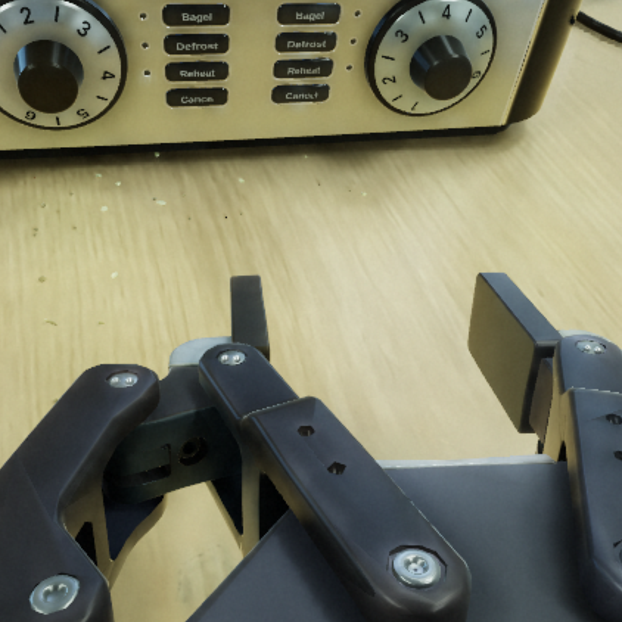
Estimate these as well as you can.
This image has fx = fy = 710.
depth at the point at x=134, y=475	12.2 cm
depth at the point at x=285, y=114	27.6 cm
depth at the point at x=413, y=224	27.3 cm
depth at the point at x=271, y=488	10.4 cm
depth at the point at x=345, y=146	30.7 cm
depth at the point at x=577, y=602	8.1 cm
